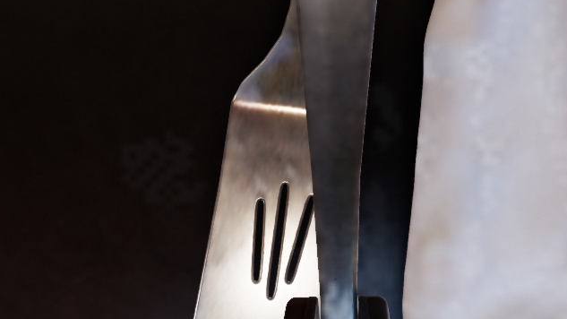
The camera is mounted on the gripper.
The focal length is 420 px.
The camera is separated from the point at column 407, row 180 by 6.8 inches.
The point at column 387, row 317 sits 3.3 inches from the camera.
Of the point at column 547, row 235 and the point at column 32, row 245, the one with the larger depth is the point at column 32, row 245.
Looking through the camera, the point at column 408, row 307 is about 7.0 inches away.
